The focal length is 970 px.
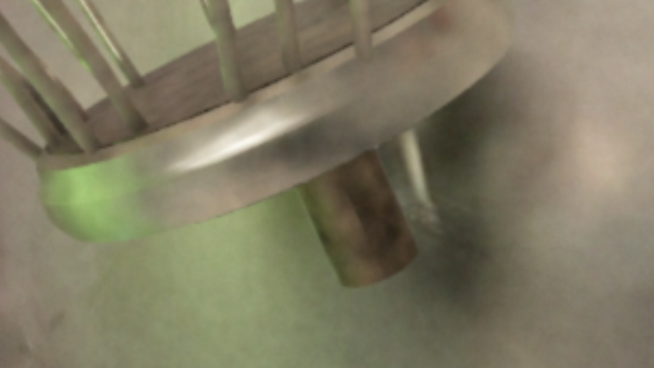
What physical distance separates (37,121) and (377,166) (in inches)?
3.37

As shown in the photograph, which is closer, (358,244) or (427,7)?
(427,7)

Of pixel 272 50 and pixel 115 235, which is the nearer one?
pixel 115 235

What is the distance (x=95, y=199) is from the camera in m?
0.198

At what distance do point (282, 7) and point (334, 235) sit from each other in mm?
88

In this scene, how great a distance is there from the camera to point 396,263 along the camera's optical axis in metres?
0.254

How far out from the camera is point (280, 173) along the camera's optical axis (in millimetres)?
185

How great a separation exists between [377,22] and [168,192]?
55 mm

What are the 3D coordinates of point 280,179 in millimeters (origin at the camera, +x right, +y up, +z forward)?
(-9, 1, 186)

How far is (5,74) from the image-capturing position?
0.220 metres

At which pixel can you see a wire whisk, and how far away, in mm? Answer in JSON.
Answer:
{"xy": [323, 121], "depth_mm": 183}

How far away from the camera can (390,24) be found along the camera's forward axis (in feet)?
0.630

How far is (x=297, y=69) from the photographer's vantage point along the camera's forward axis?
0.610 feet

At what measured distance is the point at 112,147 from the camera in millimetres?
196

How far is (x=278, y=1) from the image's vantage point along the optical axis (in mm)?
177

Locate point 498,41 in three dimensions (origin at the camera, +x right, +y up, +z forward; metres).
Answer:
(0.037, 0.030, 0.206)

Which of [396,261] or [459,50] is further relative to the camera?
[396,261]
